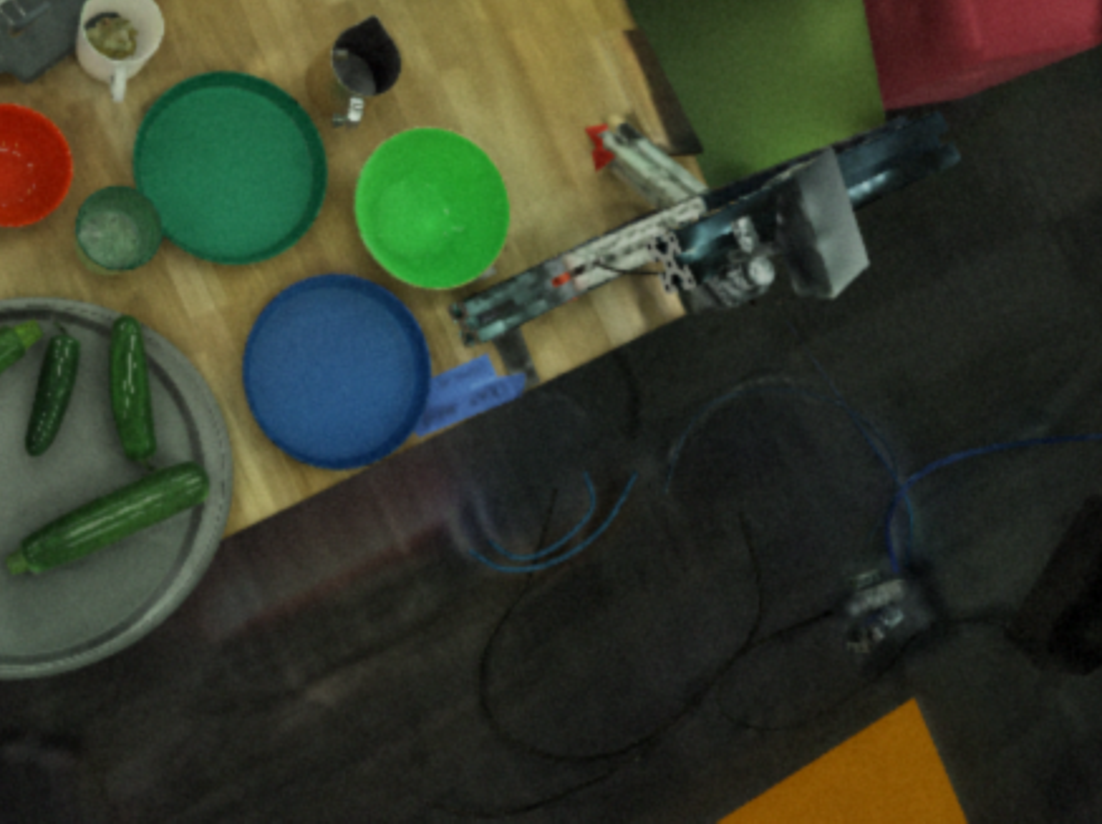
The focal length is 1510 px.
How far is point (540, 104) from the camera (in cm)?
156.1
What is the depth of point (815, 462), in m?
2.44
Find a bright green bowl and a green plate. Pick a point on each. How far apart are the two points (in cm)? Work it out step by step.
Bright green bowl: pixel (447, 190), depth ≈ 150.1 cm
Green plate: pixel (223, 205), depth ≈ 142.9 cm
Difference in the image plane ≈ 21.3 cm
Depth difference = 150.1 - 142.9 = 7.2 cm
Distance = sqrt(difference in the image plane^2 + depth difference^2) = sqrt(21.3^2 + 7.2^2) = 22.5 cm
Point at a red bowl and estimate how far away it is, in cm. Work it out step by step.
Position in the image: (6, 152)
Edges: (7, 103), (7, 226)
Apparent size = 226 - 103 = 123 px
True size ≈ 10.9 cm
Distance = focal length * true size / apparent size = 1510 * 10.9 / 123 = 133.8 cm
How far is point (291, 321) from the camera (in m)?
1.44
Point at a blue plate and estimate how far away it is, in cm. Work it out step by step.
Position in the image: (346, 341)
Edges: (336, 274), (336, 470)
Apparent size = 470 - 274 = 196 px
True size ≈ 18.6 cm
Distance = focal length * true size / apparent size = 1510 * 18.6 / 196 = 143.3 cm
